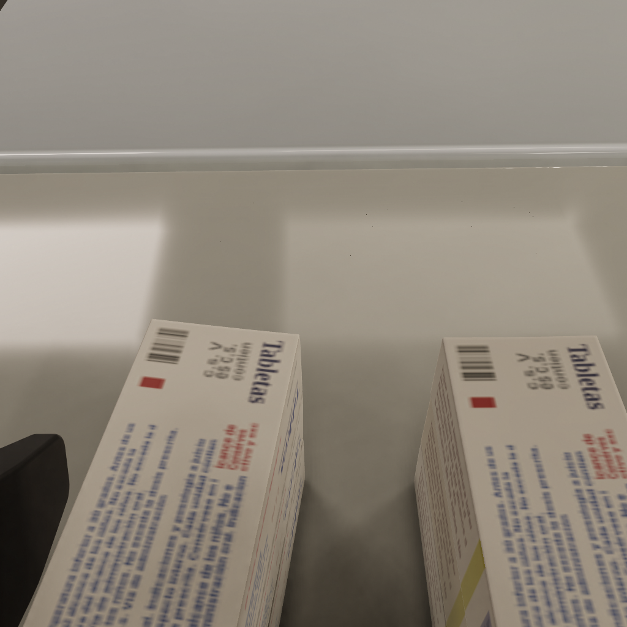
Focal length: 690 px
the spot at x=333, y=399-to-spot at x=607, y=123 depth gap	5.3 in
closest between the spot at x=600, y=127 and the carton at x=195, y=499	the carton at x=195, y=499
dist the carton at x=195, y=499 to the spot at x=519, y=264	8.5 in
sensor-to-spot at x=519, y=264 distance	12.7 in
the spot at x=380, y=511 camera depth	9.4 in
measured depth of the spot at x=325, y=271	12.6 in
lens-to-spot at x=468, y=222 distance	13.5 in
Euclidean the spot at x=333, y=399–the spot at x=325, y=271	2.9 in
